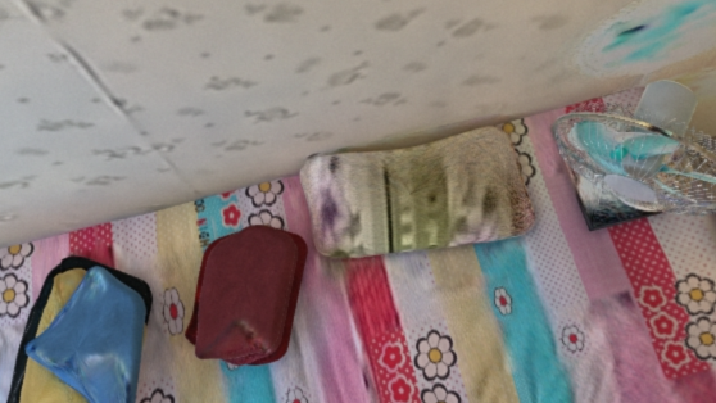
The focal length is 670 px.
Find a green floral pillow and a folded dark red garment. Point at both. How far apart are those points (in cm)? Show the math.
Green floral pillow: at (365, 199), depth ~ 146.3 cm
Folded dark red garment: at (258, 280), depth ~ 136.6 cm
Offset across the image ~ 26.9 cm
Depth offset = 146.3 - 136.6 = 9.7 cm
Distance = sqrt(offset across the image**2 + depth offset**2) = sqrt(26.9**2 + 9.7**2) = 28.6 cm
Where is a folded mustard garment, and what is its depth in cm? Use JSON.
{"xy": [46, 392], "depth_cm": 129.2}
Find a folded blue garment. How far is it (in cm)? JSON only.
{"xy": [87, 329], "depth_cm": 129.4}
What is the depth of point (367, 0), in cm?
101.6
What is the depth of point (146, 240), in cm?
153.8
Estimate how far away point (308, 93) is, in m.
1.234
